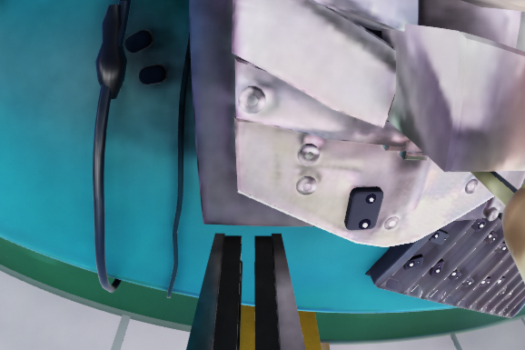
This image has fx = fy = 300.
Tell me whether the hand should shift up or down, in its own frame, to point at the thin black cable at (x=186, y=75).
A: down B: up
B: up
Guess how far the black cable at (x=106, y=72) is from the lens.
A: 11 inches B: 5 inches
B: 5 inches
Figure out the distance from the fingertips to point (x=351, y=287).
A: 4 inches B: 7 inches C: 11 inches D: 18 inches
B: 7 inches
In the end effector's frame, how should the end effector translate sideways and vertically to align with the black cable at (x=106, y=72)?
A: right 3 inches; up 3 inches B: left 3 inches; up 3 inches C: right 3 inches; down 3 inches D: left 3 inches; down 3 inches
B: left 3 inches; up 3 inches
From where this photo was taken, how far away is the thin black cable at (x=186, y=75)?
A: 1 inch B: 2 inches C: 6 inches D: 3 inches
C: 6 inches
